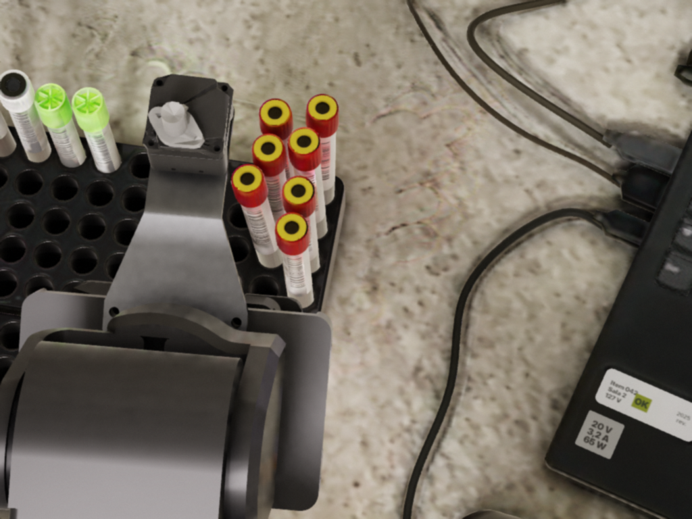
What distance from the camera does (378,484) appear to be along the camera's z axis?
0.87m

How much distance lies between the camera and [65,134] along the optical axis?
87.8 centimetres

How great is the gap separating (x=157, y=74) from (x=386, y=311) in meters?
0.18

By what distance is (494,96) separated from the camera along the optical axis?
3.104 ft

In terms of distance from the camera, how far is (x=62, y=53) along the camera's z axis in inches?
37.83

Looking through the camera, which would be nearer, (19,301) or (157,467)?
(157,467)

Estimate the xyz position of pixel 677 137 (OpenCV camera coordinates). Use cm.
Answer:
(16.9, -6.2, 93.5)

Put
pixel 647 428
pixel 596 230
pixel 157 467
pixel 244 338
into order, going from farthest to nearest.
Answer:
1. pixel 596 230
2. pixel 647 428
3. pixel 244 338
4. pixel 157 467

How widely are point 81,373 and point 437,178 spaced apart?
44.9cm

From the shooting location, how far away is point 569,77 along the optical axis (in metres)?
0.95

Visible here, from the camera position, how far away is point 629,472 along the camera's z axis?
2.804 feet

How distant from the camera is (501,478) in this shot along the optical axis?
872mm

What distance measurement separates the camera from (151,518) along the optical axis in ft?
1.62

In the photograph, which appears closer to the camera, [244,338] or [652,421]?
[244,338]

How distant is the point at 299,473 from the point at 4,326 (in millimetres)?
320

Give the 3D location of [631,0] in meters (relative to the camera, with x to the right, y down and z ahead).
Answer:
(0.150, -0.136, 0.965)

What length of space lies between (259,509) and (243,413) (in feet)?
0.10
